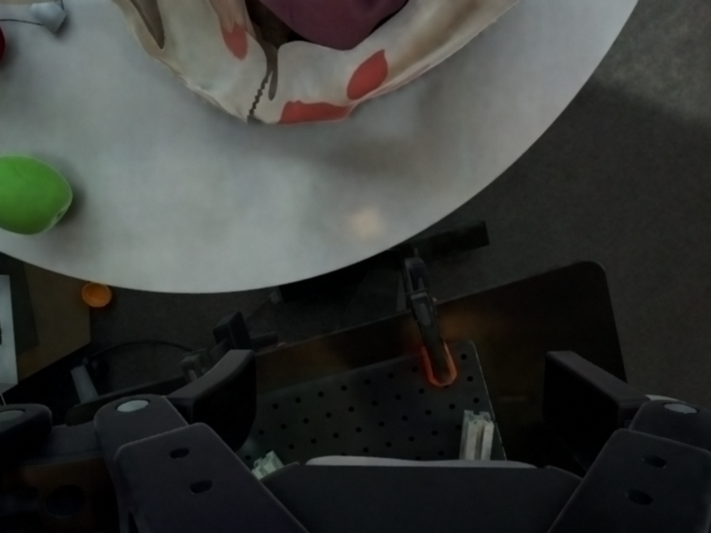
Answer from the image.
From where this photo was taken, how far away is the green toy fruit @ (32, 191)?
40.4 centimeters
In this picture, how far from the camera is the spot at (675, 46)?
100.2 centimeters
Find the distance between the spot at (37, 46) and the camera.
43.5 centimeters
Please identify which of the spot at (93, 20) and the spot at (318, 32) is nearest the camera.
the spot at (318, 32)
